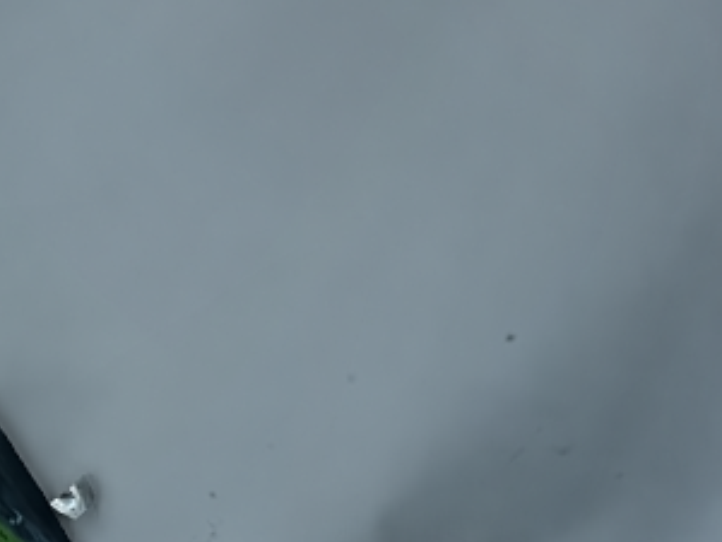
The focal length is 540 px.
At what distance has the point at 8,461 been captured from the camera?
0.501 ft

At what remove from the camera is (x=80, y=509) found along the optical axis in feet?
0.498

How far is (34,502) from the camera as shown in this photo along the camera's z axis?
0.154 metres

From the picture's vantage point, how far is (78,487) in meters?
0.152

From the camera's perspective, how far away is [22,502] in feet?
0.504

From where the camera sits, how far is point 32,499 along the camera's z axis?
154mm

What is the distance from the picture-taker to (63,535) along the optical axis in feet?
0.523

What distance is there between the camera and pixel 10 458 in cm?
15.4

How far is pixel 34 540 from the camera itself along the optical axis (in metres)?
0.156
